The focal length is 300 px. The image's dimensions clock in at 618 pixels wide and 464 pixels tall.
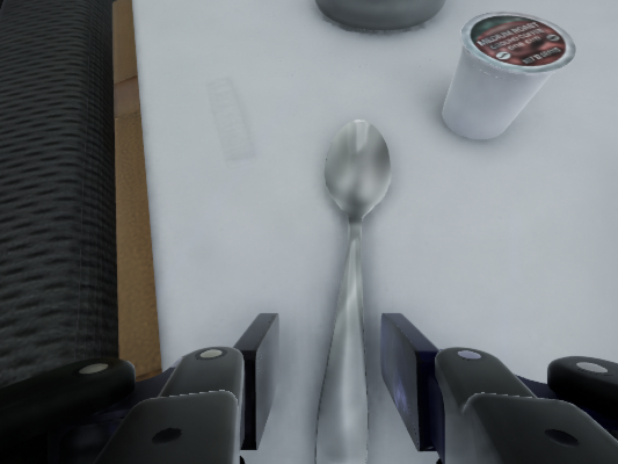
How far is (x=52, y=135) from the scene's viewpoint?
0.264 meters

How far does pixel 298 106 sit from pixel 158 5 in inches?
7.12

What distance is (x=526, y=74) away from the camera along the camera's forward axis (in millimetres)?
124

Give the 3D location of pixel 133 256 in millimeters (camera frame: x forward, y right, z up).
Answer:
(187, -108, -15)

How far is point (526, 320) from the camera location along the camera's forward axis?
0.118 meters

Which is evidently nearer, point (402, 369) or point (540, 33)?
point (402, 369)

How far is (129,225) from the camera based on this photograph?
0.198 meters

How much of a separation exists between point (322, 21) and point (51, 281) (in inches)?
10.64

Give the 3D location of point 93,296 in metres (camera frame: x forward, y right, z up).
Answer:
(0.211, -0.150, -0.045)

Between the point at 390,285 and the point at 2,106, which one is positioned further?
the point at 2,106

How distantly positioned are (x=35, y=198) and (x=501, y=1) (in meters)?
0.397

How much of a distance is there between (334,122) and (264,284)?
0.107 metres

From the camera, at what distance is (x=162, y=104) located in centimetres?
19.4

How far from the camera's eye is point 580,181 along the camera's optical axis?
0.149 m

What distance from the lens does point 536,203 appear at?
144 millimetres

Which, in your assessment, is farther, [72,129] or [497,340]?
[72,129]

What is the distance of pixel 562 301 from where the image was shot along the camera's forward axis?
121mm

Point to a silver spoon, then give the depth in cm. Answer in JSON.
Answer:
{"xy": [361, 149], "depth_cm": 16.3}
